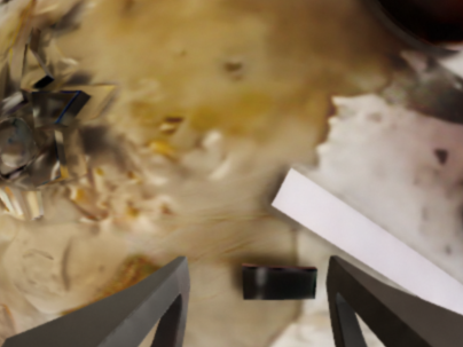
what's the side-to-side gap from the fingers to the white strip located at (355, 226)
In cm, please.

4.3 cm to the right

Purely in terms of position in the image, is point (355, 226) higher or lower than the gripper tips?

higher

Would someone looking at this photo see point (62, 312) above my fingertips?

no

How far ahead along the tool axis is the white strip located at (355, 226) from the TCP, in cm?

2.3 cm

